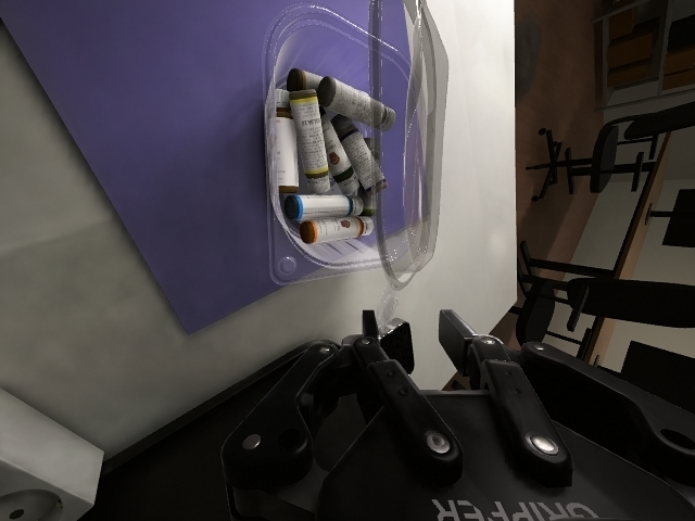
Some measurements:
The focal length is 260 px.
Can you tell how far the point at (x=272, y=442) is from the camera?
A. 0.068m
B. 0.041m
A
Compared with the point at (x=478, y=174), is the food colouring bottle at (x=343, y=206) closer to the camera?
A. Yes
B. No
A
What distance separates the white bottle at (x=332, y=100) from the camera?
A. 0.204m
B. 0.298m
A
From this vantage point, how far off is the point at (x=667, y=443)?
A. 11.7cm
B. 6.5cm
B
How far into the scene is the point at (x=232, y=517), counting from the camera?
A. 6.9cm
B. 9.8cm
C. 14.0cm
A
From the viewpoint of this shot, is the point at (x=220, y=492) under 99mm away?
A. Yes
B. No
B
